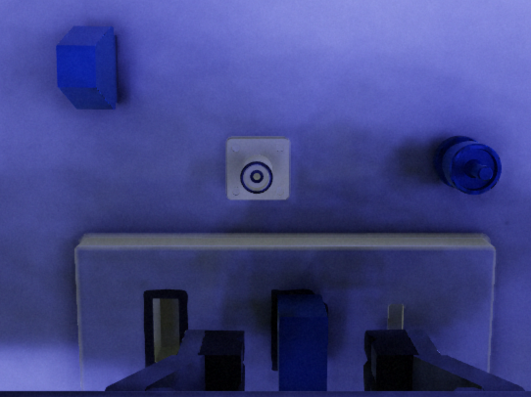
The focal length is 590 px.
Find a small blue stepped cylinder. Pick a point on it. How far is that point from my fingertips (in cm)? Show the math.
Where the fingertips would meet: at (304, 355), depth ~ 15.3 cm
Small blue stepped cylinder: at (460, 171), depth ~ 15.6 cm
Ahead = object depth - fingertip depth = 15.6 - 15.3 = 0.3 cm
Right of the fingertips ~ 4.1 cm
Down from the fingertips ~ -4.7 cm
Total distance = sqrt(ahead**2 + right**2 + down**2) = sqrt(0.3**2 + 4.1**2 + (-4.7)**2) = 6.2 cm
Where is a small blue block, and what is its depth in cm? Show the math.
Location: (97, 83)
Edges: (87, 26), (87, 109)
Span in pixels = 109 - 26 = 83 px
Real span ~ 2.1 cm
Distance = focal length * real span / span in pixels = 590 * 2.1 / 83 = 14.9 cm
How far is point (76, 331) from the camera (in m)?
0.176
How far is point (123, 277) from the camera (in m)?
0.165
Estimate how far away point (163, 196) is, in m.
0.170
